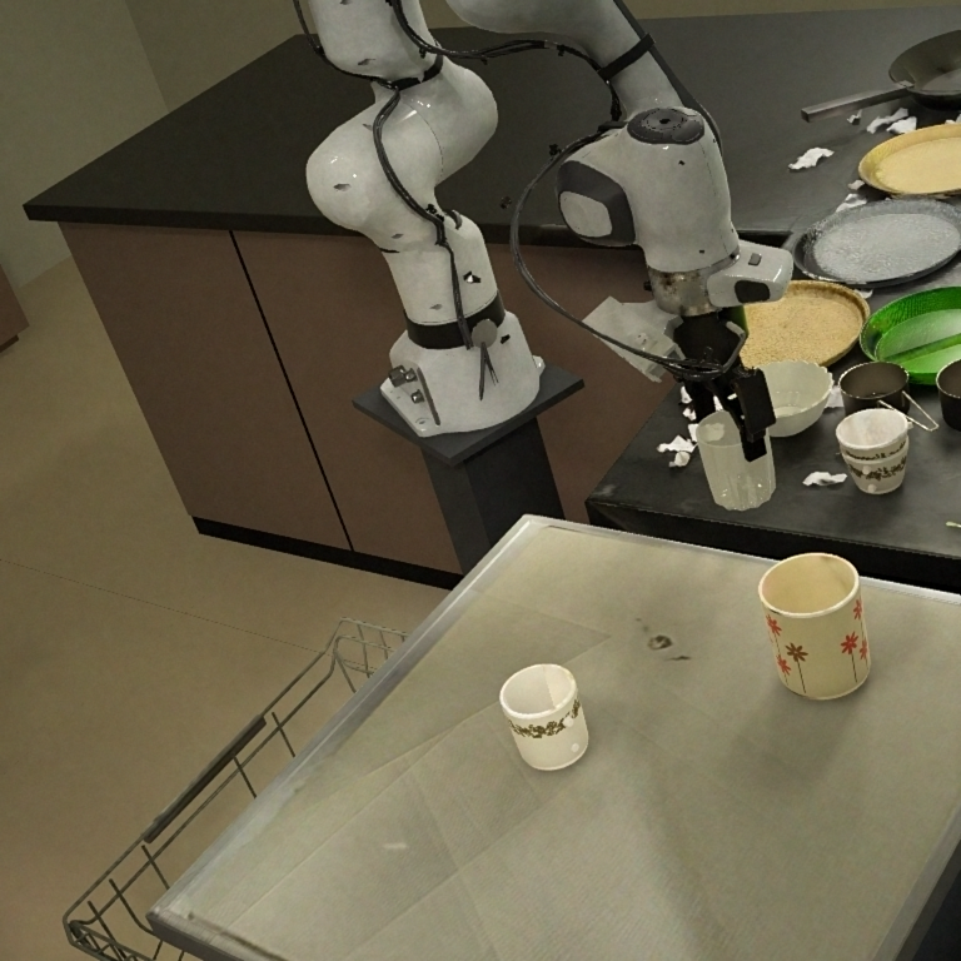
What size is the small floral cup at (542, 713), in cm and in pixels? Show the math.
Real size: about 9.0 cm
Edge pixels: (531, 667), (557, 769)
Size in the image = sqrt((557 - 531)^2 + (769 - 667)^2) = 105 px
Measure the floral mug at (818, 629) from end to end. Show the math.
Real size: about 12.5 cm
Edge pixels: (800, 554), (836, 698)
Size in the image = sqrt((836 - 800)^2 + (698 - 554)^2) = 148 px
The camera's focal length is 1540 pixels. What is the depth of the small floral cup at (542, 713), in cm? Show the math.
Depth = focal length * real size / size in the image = 1540 * 9.0 / 105 = 132.0 cm
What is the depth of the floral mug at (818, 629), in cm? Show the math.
Depth = focal length * real size / size in the image = 1540 * 12.5 / 148 = 130.1 cm
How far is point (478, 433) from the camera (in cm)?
180.8
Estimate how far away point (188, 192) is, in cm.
281.8
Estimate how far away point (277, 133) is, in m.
2.96
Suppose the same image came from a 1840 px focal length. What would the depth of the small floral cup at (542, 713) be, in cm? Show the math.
Depth = focal length * real size / size in the image = 1840 * 9.0 / 105 = 157.7 cm
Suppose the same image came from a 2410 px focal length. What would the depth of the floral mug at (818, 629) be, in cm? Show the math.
Depth = focal length * real size / size in the image = 2410 * 12.5 / 148 = 203.5 cm
